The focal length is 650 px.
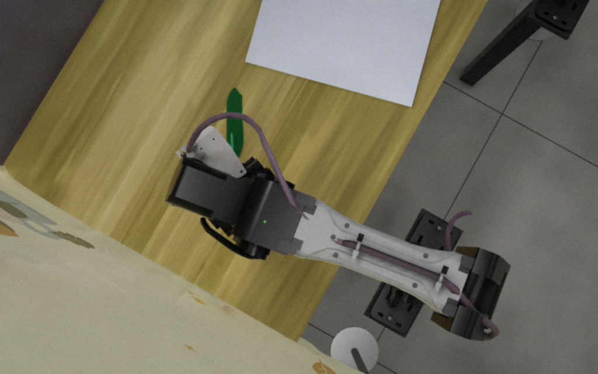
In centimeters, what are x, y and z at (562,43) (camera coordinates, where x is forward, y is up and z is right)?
(189.6, 42.0, 77.0)

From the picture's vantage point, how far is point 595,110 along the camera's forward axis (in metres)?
1.882

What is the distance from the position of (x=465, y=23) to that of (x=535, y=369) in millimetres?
1120

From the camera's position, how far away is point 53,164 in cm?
113.1

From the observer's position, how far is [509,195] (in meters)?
1.866

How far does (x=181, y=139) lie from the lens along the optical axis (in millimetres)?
1134

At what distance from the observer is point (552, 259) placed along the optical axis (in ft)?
6.079

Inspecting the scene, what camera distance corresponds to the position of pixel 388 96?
1135 mm

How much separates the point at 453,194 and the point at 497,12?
553mm

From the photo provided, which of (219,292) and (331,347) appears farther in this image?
(331,347)

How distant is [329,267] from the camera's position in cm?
111.8

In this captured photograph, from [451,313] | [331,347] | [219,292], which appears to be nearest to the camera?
[451,313]

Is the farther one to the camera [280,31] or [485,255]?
[280,31]

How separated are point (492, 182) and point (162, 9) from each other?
3.661ft

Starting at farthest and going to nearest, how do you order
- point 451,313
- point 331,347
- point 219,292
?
point 331,347 > point 219,292 > point 451,313

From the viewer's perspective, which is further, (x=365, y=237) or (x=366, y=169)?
(x=366, y=169)

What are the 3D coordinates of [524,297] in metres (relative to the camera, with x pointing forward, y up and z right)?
(1.846, -0.314, 0.643)

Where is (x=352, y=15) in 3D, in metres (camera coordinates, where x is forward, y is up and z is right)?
(1.145, 0.303, 0.094)

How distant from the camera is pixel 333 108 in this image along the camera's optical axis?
1.137m

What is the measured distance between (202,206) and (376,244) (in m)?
0.193

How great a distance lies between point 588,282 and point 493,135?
498 mm

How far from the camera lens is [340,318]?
1.843 metres

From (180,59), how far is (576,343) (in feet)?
4.539
